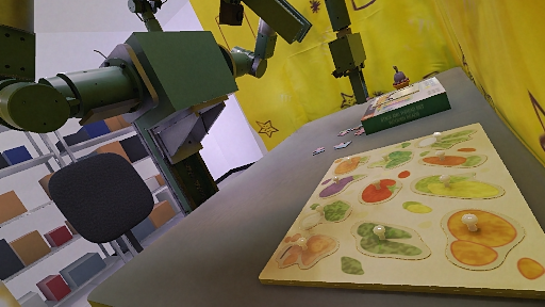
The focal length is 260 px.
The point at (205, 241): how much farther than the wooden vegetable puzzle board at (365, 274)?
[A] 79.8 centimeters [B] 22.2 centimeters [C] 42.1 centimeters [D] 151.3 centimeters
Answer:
[B]
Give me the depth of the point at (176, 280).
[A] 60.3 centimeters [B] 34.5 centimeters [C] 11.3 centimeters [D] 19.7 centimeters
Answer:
[B]
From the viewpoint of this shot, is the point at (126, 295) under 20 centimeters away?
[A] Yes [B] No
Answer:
[B]
